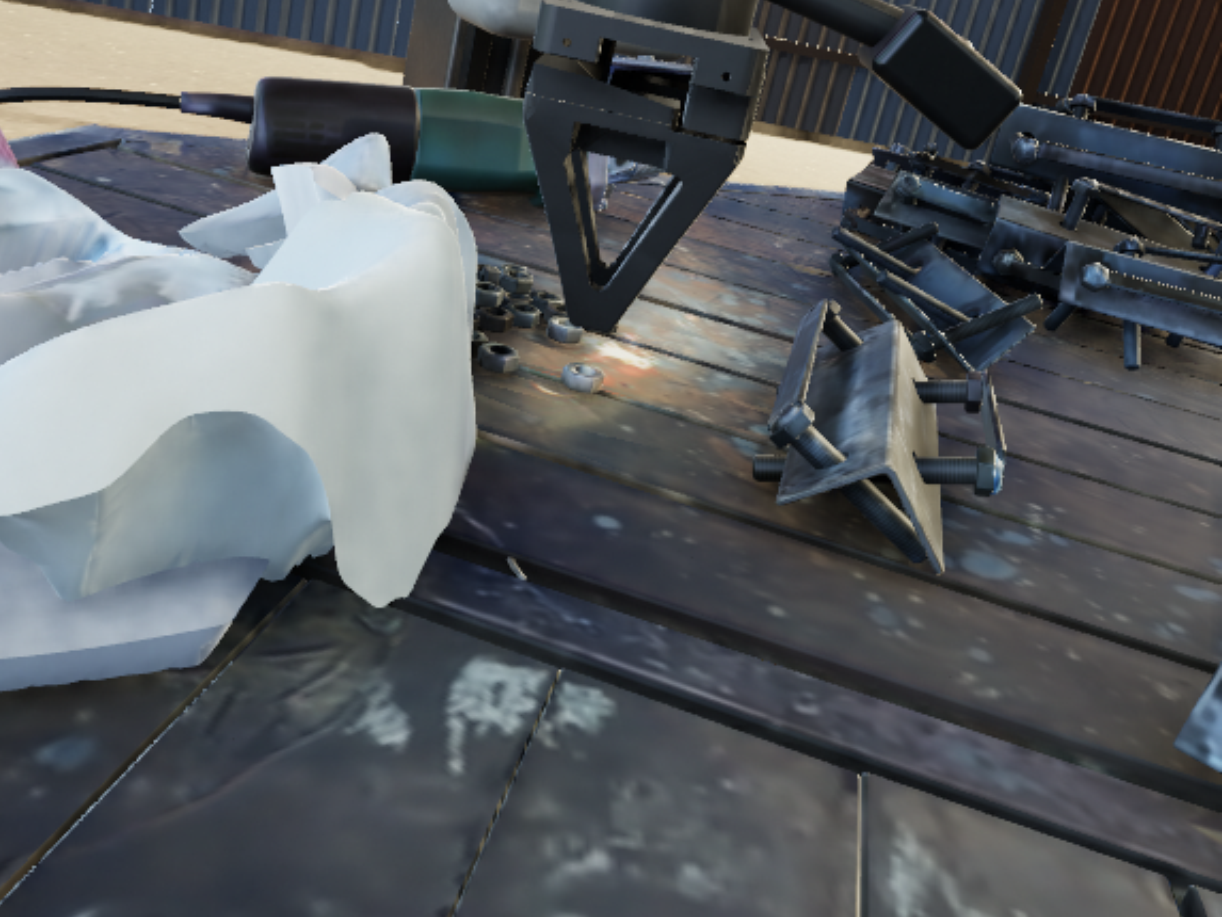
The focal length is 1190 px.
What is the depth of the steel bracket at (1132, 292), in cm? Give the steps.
True size ≈ 6.9 cm
Edges: (1132, 239), (1132, 371)
Size in the image = 371 - 239 = 132 px
Distance = focal length * true size / size in the image = 1190 * 6.9 / 132 = 62.2 cm
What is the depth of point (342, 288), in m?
0.253
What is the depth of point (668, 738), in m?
0.248
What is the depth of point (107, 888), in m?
0.186
